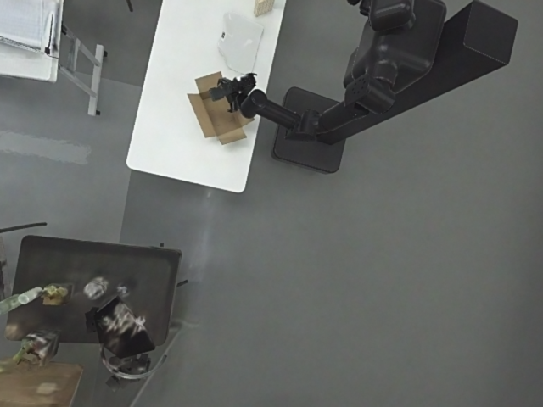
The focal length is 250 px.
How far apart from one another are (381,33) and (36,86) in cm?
228.9

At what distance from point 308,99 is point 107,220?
5.938 feet

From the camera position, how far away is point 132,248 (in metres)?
1.302

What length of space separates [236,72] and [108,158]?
1.254 metres

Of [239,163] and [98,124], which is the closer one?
[239,163]

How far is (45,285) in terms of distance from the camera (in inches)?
48.48

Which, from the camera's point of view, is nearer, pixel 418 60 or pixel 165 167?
pixel 418 60

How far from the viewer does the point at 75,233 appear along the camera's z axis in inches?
74.19

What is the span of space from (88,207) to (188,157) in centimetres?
115.6

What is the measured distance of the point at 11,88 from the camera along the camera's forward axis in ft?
5.832

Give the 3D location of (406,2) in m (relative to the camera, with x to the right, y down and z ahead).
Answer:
(0.371, -0.551, 0.691)

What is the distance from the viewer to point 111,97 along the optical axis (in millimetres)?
1905

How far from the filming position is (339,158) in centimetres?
204.4

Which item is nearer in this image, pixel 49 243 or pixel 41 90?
pixel 49 243

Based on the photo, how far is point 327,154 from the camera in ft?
6.637

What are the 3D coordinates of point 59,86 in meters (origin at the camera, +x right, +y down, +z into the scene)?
(-1.543, -0.851, 1.836)

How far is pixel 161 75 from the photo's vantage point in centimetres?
125.9
